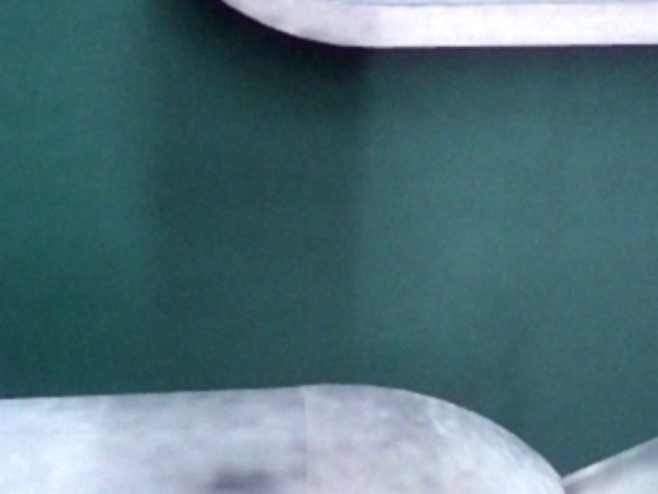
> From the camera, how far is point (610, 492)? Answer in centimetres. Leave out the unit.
9.7
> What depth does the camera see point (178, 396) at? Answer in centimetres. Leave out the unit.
9.8
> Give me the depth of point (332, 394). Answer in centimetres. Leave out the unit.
9.8
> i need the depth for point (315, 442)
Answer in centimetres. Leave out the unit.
9.0
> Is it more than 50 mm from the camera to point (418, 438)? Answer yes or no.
yes
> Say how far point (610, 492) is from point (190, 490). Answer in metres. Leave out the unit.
0.037
